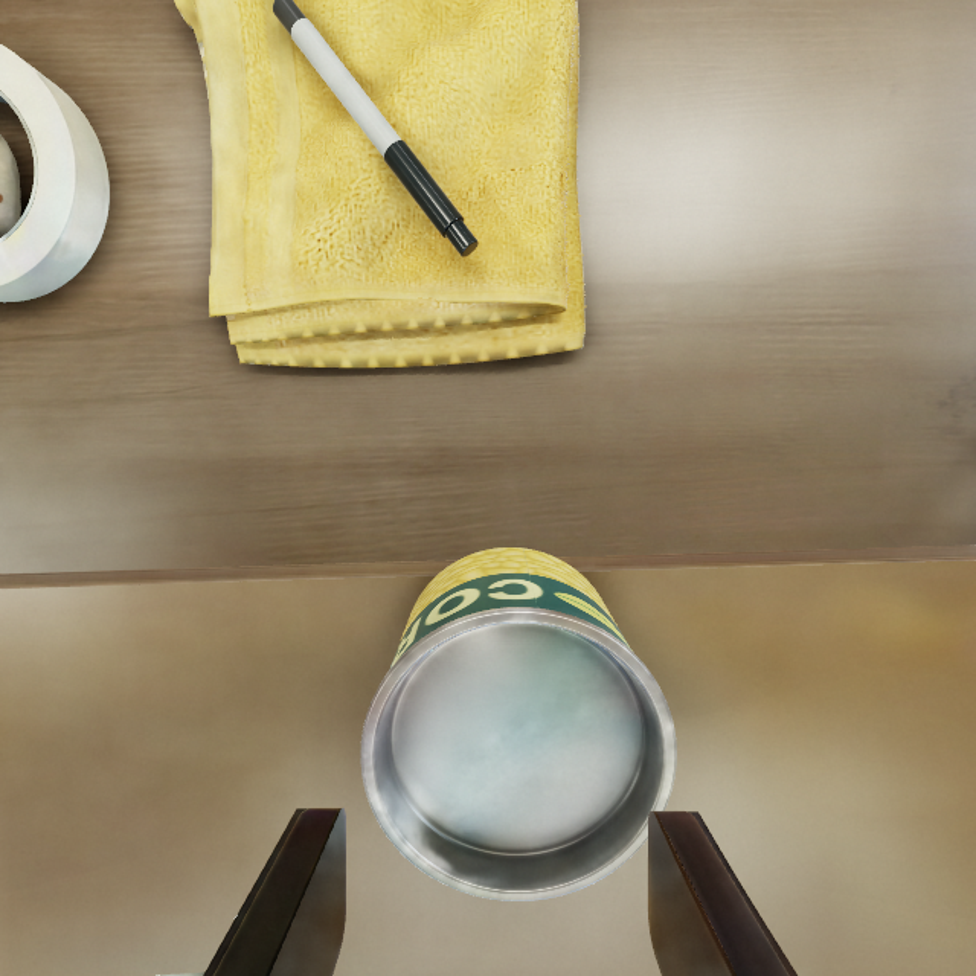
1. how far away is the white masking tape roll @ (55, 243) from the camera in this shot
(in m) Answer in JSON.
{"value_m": 0.259}
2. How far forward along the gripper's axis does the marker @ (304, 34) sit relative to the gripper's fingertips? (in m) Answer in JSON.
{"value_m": 0.157}
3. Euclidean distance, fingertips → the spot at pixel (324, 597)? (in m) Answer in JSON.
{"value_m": 0.097}
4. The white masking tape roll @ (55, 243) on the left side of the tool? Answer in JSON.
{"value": true}
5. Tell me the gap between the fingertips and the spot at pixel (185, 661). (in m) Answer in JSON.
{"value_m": 0.125}
